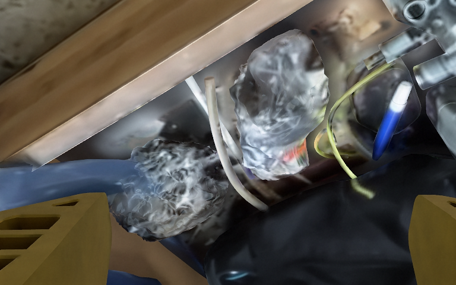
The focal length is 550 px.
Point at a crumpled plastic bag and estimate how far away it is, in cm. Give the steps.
Position in the image: (268, 105)
Opposite edges: (235, 113), (329, 97)
Span in the image = sqrt((329 - 235)^2 + (113 - 97)^2) = 95 px
Physical span ≈ 6.4 cm
Distance = focal length * physical span / span in the image = 550 * 6.4 / 95 = 37.1 cm
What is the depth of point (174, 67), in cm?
29.4
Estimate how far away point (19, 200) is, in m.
0.337
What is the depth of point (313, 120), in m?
0.367
